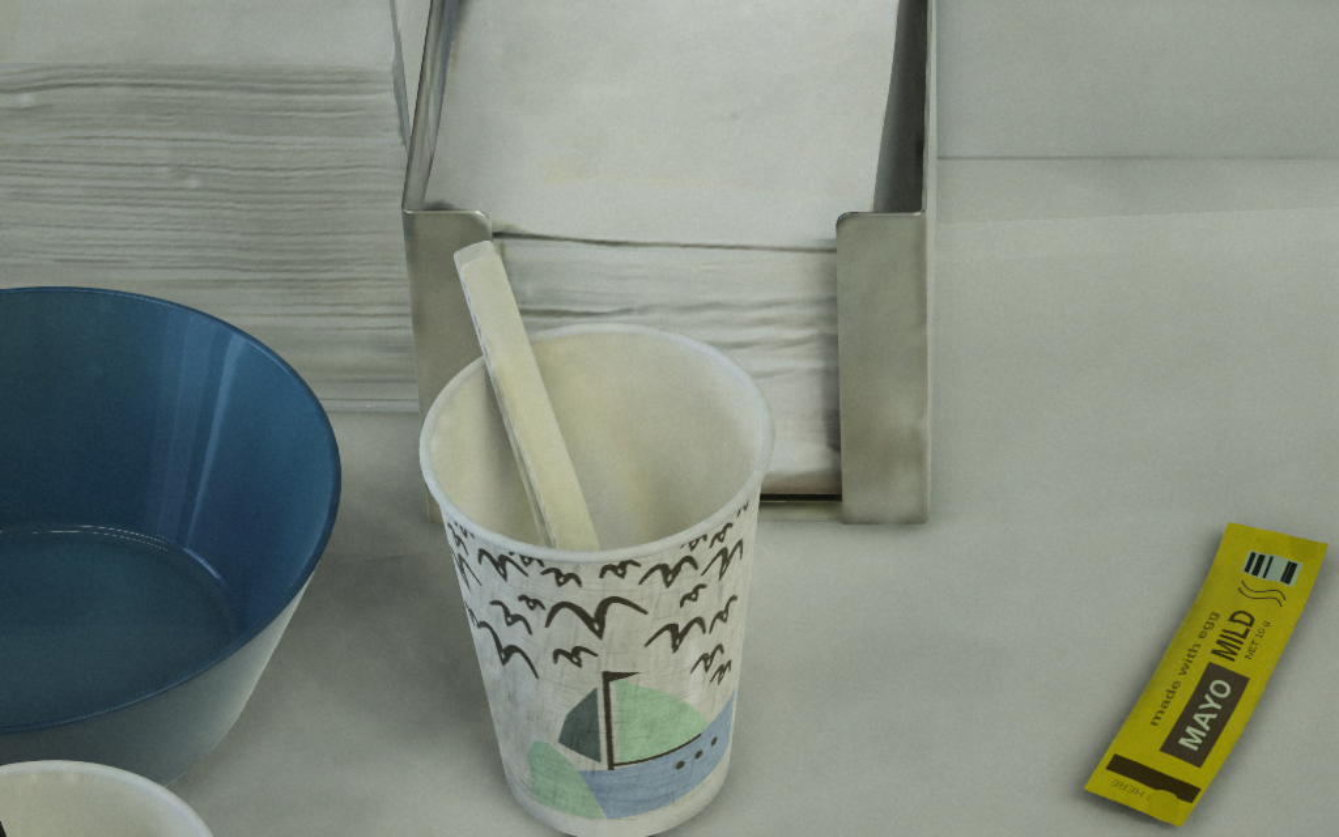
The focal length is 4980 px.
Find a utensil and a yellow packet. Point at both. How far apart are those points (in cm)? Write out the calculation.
Utensil: at (511, 339), depth ≈ 125.8 cm
Yellow packet: at (1189, 693), depth ≈ 131.1 cm
Gap in the image plane ≈ 19.9 cm
Depth gap = 131.1 − 125.8 = 5.3 cm
Distance = √(gap in the image plane² + depth gap²) = √(19.9² + 5.3²) = 20.6 cm
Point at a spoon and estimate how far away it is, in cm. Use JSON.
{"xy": [484, 249], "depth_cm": 125.7}
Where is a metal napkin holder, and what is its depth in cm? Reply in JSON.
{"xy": [885, 495], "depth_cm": 136.9}
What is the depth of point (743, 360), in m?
1.35
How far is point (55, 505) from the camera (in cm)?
138.3
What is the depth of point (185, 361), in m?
1.36
